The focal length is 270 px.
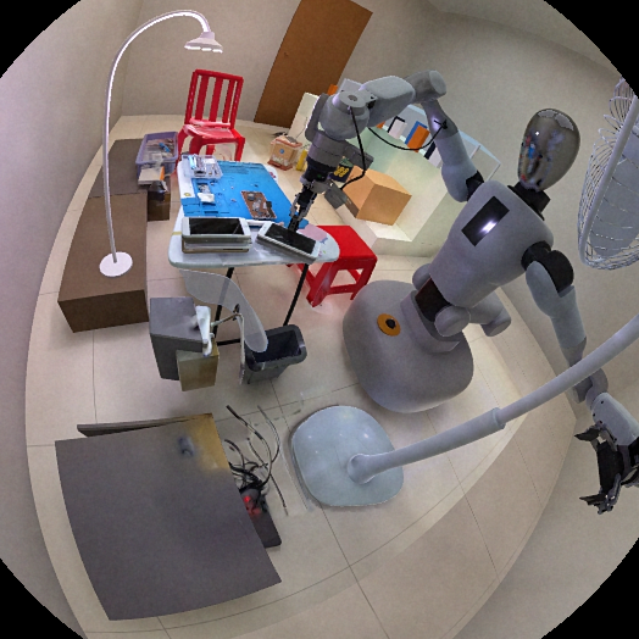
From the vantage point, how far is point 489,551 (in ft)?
2.420

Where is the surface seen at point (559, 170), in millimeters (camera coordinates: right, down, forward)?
(584, -358, 402)

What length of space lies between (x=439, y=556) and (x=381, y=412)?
67.2 centimetres

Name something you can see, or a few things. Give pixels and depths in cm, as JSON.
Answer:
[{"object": "red plastic chair", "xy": [207, 128], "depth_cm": 124.9}, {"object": "floor fan", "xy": [340, 471], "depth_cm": 74.6}, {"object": "translucent grey sheet", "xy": [206, 288], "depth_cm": 56.3}, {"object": "phone screen", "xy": [220, 228], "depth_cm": 54.9}]

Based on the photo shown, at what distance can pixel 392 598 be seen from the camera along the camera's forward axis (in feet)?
1.807

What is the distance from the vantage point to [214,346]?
0.538 meters

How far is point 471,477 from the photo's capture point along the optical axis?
95.9 centimetres

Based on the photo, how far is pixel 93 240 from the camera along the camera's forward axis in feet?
2.400

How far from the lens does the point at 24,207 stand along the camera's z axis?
0.495 m

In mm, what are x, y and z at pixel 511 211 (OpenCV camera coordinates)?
(491, -273, 532)

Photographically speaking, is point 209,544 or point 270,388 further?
point 270,388

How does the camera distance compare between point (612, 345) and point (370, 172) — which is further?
point (370, 172)

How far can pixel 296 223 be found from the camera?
0.553 meters

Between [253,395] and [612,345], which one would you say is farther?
[253,395]

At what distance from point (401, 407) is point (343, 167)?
167.0 centimetres

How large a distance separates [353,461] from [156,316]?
2.232 feet

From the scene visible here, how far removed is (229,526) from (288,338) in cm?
57.5

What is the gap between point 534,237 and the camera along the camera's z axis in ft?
1.655
